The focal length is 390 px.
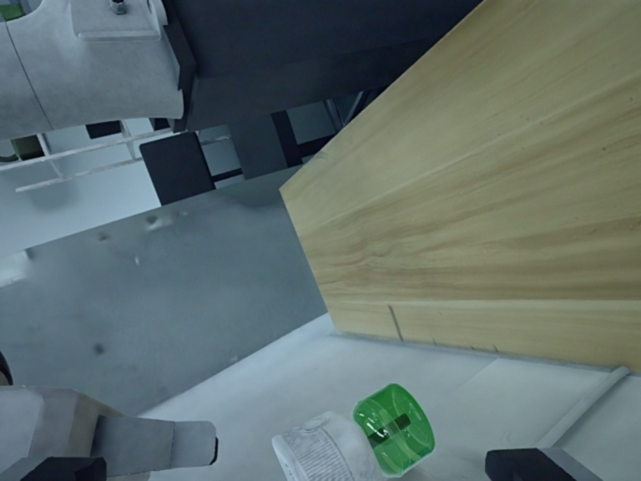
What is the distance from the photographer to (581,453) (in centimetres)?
24.8

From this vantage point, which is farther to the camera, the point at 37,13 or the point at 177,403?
the point at 177,403

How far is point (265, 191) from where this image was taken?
1078 mm

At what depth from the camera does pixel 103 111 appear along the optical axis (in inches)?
17.24

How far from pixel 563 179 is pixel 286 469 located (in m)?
0.275

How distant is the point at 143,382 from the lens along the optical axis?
0.848 m

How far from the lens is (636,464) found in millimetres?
224

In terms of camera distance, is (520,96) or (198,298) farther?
(198,298)

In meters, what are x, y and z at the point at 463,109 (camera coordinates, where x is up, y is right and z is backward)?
(0.115, 0.126, -0.343)

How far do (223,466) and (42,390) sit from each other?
1.237 feet

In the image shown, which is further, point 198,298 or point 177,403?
point 198,298

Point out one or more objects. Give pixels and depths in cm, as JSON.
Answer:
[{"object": "power strip cable", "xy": [542, 444], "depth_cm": 25.5}]

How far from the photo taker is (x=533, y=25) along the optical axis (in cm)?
27.0

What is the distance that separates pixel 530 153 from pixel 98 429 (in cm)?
32.6

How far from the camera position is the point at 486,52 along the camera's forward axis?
30.6cm

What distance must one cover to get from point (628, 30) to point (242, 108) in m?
0.434

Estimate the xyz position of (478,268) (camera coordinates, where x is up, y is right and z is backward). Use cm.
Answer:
(-2.8, 15.9, -39.4)

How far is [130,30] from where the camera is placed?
406 mm
